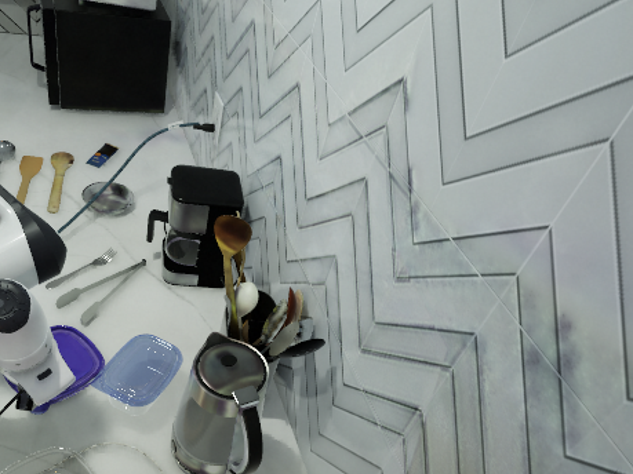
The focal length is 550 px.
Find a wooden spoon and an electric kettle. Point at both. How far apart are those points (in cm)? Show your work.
Wooden spoon: pixel (236, 228), depth ≈ 107.0 cm
Electric kettle: pixel (232, 426), depth ≈ 87.6 cm
Difference in the image plane ≈ 33.7 cm
Depth difference = 107.0 - 87.6 = 19.4 cm
Distance = √(difference in the image plane² + depth difference²) = √(33.7² + 19.4²) = 38.9 cm
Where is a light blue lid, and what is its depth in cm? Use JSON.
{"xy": [144, 375], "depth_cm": 102.8}
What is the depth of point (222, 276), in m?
1.32
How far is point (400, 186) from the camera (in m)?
0.71
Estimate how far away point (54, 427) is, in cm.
98.8
